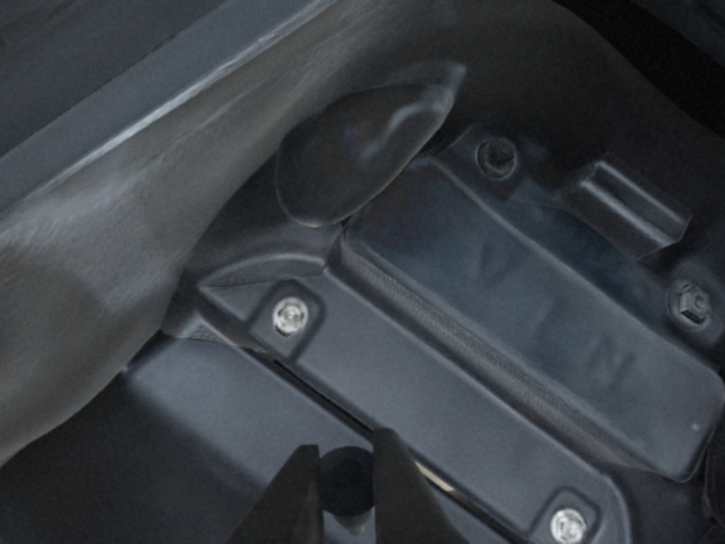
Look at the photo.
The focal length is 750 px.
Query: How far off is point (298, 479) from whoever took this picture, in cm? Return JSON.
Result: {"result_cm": 9.7}
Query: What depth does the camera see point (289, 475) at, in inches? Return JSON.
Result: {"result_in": 3.9}
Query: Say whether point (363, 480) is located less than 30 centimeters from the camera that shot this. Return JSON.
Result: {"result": true}
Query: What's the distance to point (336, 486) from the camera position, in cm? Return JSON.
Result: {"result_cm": 11.0}
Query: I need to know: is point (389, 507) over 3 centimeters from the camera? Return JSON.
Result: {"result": true}
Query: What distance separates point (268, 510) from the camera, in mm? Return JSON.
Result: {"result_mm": 88}
